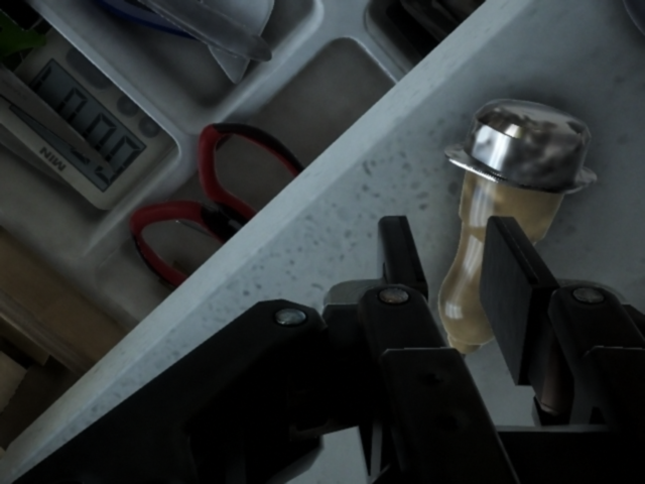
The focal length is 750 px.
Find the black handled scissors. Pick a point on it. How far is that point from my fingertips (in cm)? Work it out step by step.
Where the fingertips would meet: pixel (444, 255), depth ≈ 17.5 cm
Black handled scissors: pixel (200, 24), depth ≈ 33.4 cm
Ahead = object depth - fingertip depth = 33.4 - 17.5 = 15.9 cm
Right of the fingertips ≈ -8.3 cm
Down from the fingertips ≈ -10.0 cm
Straight-line distance = sqrt(ahead^2 + right^2 + down^2) = sqrt(15.9^2 + (-8.3)^2 + (-10.0)^2) = 20.5 cm
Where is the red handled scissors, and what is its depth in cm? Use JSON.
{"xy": [211, 220], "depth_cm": 36.1}
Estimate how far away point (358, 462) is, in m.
0.29
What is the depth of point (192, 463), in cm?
9.1
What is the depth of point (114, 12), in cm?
35.6
